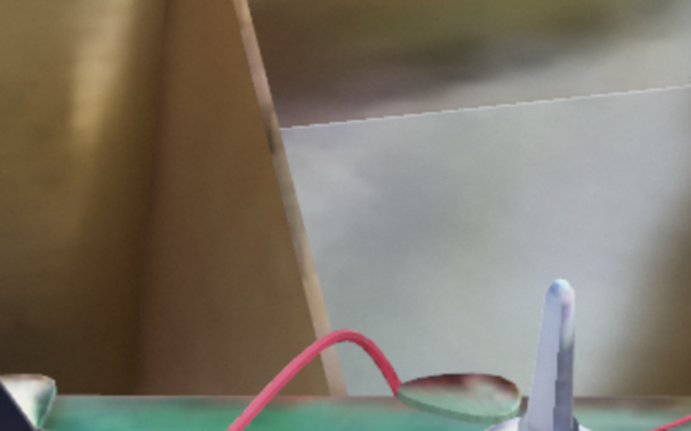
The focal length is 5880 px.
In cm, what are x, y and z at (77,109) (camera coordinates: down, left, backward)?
(-3.4, 8.6, -188.7)

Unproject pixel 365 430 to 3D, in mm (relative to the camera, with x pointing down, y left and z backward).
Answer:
(44, -4, -1213)

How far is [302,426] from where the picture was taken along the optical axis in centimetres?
121.2

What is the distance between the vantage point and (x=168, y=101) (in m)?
1.873

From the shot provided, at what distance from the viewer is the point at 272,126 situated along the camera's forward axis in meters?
1.723

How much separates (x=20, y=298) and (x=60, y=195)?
4.8 cm

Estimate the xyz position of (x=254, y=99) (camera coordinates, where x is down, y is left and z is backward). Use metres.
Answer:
(-0.034, 0.027, -1.733)

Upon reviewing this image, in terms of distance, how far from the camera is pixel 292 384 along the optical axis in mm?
1721

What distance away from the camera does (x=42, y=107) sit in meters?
1.883

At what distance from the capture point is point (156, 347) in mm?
1940

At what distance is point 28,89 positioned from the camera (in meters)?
1.875

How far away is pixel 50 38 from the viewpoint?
1.861m

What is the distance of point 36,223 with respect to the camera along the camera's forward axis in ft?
6.304
